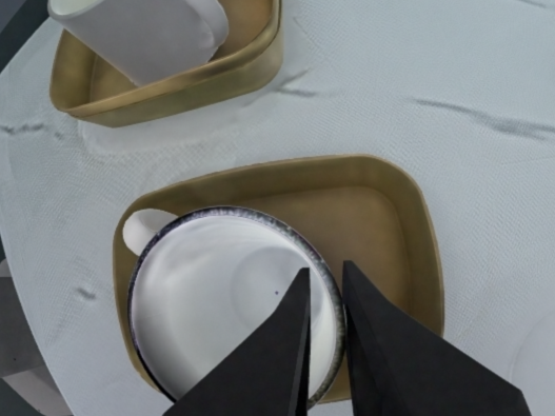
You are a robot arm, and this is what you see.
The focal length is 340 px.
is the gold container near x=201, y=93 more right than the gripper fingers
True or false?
False
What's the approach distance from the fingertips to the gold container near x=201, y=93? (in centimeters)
10.9
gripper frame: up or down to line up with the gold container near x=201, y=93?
up
